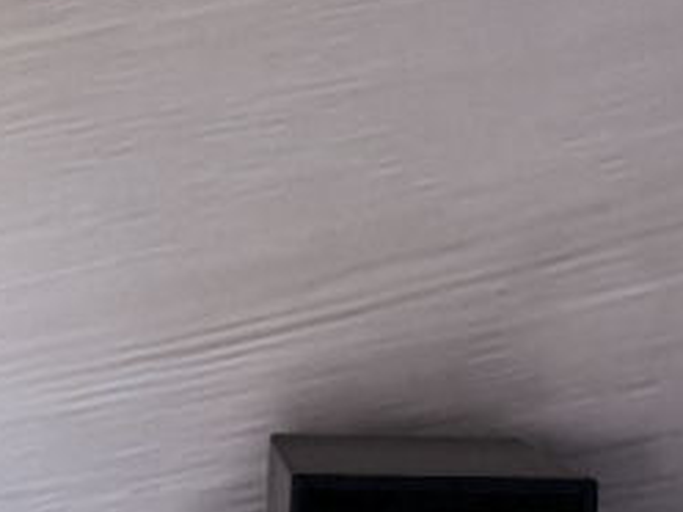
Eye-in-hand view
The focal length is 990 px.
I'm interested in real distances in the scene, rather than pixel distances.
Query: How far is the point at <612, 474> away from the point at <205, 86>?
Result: 4.4 inches
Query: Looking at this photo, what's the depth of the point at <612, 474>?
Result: 8.1 inches
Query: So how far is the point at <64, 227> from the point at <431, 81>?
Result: 3.0 inches
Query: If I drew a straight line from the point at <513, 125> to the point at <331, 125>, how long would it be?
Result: 1.4 inches
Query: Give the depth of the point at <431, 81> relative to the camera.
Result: 7.8 inches
